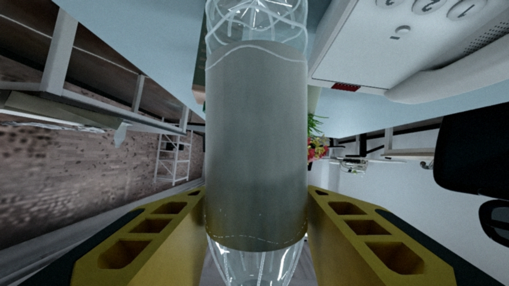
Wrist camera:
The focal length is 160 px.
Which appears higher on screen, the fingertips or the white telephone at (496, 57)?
The white telephone at (496, 57) is higher in the image.
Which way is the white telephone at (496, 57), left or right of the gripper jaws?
The white telephone at (496, 57)? right.
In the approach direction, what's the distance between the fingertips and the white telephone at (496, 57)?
Estimated 6.8cm.
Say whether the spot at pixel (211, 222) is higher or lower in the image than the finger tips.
The spot at pixel (211, 222) is lower in the image.
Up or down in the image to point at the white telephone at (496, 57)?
Move up in the image.
